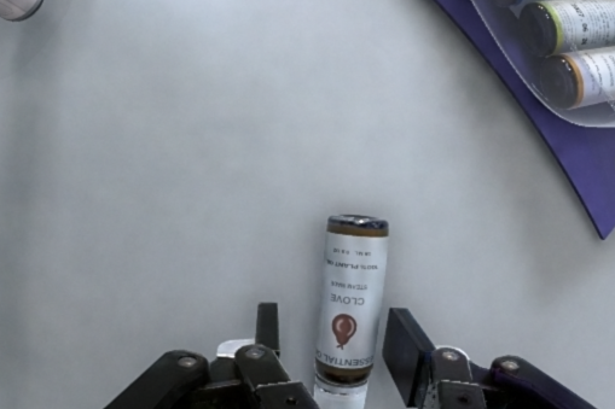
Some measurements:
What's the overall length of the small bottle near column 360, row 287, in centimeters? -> Roughly 6.4 cm.
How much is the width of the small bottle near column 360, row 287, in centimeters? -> Roughly 2.3 cm.
